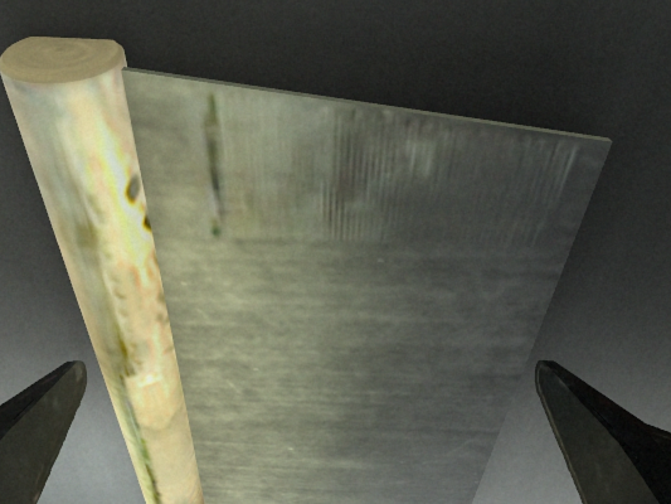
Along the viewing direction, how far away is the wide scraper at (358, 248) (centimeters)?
Depth: 10.4 cm.
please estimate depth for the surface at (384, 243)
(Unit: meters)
The camera is 0.104 m from the surface at (384, 243).
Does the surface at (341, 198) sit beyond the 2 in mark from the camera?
yes
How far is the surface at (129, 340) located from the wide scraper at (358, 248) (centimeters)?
They're about 4.8 cm apart.
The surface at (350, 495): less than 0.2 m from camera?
yes
